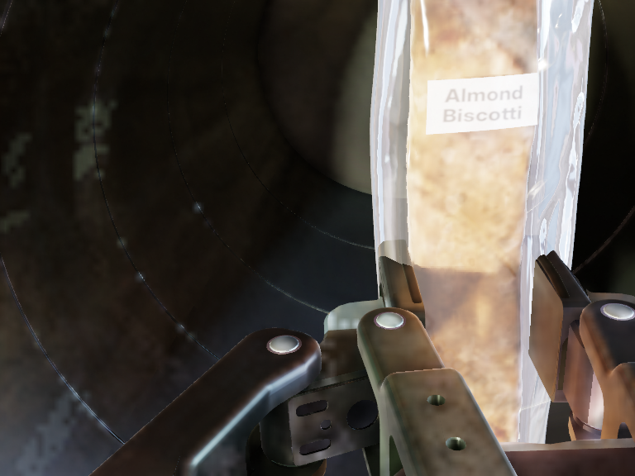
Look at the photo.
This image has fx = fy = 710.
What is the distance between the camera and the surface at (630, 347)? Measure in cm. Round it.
11 cm
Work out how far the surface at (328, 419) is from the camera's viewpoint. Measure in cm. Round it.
12 cm
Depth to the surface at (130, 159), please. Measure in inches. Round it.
11 in
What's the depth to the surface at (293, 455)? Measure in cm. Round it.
12 cm
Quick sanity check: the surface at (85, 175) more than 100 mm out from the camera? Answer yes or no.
yes
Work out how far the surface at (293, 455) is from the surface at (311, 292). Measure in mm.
224 mm
